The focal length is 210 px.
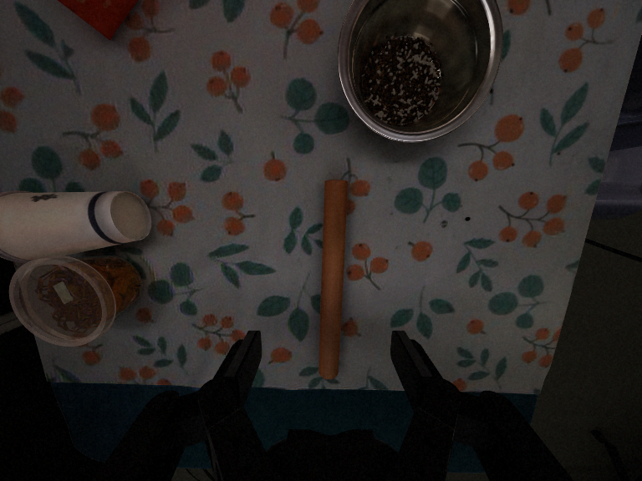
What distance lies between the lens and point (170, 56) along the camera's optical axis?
0.213m

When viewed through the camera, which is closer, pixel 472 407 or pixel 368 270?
pixel 472 407

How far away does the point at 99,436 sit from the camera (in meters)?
0.316

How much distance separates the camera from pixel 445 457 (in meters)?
0.063

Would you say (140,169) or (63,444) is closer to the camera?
(140,169)

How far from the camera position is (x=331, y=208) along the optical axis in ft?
0.714

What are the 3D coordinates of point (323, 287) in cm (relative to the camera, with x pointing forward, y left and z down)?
(23.9, -0.3, 5.4)

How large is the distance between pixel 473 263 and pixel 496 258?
27 mm

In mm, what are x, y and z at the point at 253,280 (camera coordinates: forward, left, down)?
(262, 84, 50)

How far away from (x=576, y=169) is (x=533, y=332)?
204 millimetres

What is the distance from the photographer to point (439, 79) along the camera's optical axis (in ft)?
0.691

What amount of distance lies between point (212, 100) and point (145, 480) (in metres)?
0.279

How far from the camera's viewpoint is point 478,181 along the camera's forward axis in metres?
0.236

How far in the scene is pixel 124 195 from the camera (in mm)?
218

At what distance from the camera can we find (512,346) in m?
0.277

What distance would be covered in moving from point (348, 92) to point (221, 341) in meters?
0.322

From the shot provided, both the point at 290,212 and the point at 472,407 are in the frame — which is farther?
the point at 290,212
